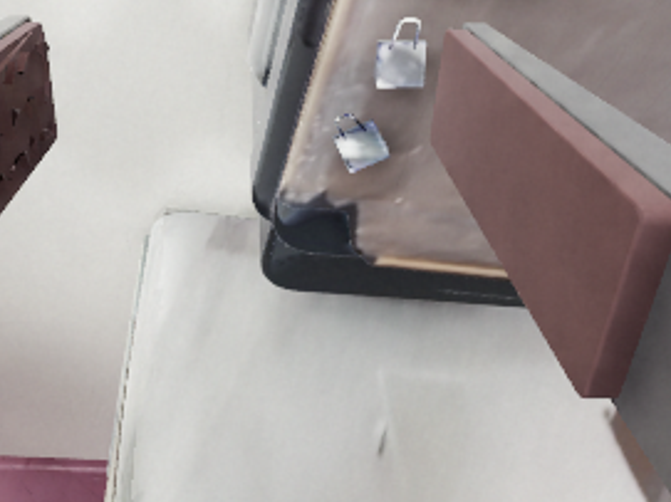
<question>The small metal fastener at x=392, y=63 and the spot at pixel x=318, y=176: which is further from the camera?</question>
<answer>The spot at pixel x=318, y=176.</answer>
<question>I want to know how far the spot at pixel x=184, y=490 is from the camera.</question>
<answer>339 millimeters.</answer>
<question>Determine whether the spot at pixel x=115, y=201 is positioned farther from the camera than the spot at pixel x=476, y=144. Answer yes or no.</question>
<answer>Yes.</answer>
<question>What's the depth to the spot at pixel x=209, y=28?</question>
<answer>348 millimeters.</answer>
<question>Looking at this photo, what's the depth of the spot at pixel x=526, y=453?</question>
<answer>426 millimeters.</answer>
<question>Estimate how far from the lens the spot at pixel x=350, y=90 is.</question>
<answer>205 millimeters.</answer>
<question>how far is it the spot at pixel x=209, y=28 to the small metal fastener at x=392, y=63</question>
<answer>198 millimeters.</answer>
